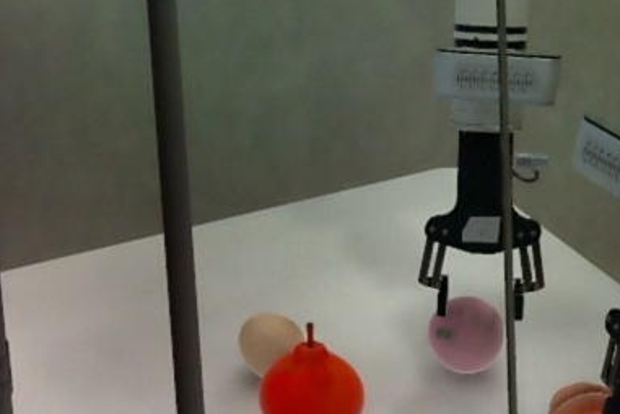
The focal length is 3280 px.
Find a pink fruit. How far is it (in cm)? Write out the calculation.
Location: (482, 333)
Edges: (427, 334), (504, 334)
Span in the image = 504 - 427 = 77 px
Actual span ~ 6.4 cm
Distance from the camera = focal length * actual span / span in the image = 3280 * 6.4 / 77 = 272.6 cm
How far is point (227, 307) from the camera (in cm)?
285.8
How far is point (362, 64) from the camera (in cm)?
354.9
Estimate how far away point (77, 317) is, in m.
2.85
